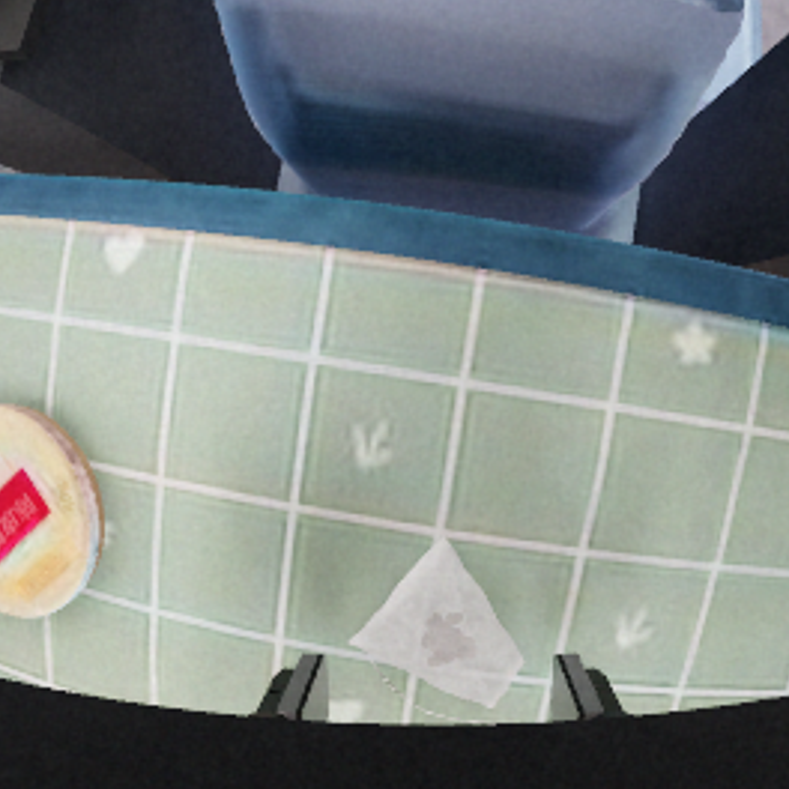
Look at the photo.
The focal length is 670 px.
Is the fingertip distance to pixel 150,626 shorter than 20 cm?

Yes.

The gripper needs to line up with the tea bag @ 473,664; what side-to-side move does that take (centimeters)?

Right 1.1 cm.

Robot, how far forward along the gripper's pointing direction is the tea bag @ 473,664 from your fingertips (centimeters)?

About 1.4 cm.

